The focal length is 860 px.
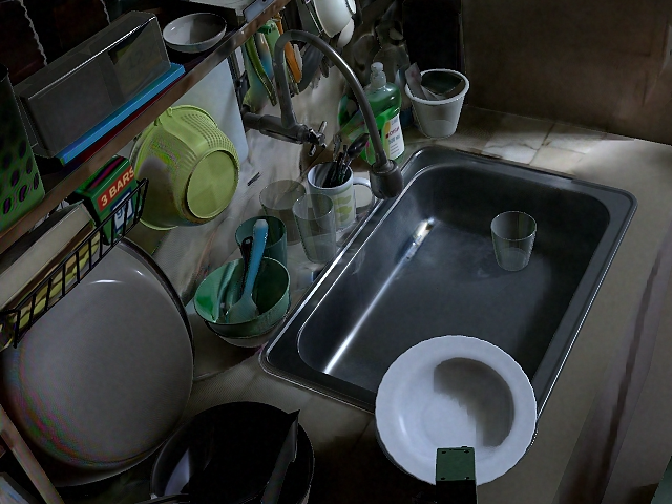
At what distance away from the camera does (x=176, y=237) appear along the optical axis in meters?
1.391

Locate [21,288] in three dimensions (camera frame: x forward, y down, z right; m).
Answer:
(0.918, 0.039, -0.337)

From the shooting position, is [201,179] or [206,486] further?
[201,179]

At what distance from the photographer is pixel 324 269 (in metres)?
1.483

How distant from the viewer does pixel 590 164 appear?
1.610 metres

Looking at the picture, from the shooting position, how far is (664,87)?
1.553 meters

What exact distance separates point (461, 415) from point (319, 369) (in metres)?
0.382

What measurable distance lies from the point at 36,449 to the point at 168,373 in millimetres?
192

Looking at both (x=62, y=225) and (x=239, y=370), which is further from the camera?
(x=239, y=370)

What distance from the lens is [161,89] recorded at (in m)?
0.969

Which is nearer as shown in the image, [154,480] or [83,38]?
[83,38]

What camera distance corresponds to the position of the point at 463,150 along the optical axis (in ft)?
5.533

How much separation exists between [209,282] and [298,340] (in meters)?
0.171

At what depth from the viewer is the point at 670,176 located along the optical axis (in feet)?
5.112

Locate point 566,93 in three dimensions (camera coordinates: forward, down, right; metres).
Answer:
(1.662, -0.306, 0.447)

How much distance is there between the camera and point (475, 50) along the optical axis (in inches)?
66.92

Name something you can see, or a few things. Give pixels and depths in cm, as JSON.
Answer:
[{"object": "white scalloped bowl", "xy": [432, 413], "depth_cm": 114.3}, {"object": "black frying pan", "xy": [230, 481], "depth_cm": 109.8}, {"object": "clear drinking glass", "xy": [305, 210], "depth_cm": 148.2}, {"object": "blue-green spatula", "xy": [260, 228], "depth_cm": 140.1}, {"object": "translucent box", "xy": [77, 118], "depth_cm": 88.6}]

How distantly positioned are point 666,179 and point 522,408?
677 mm
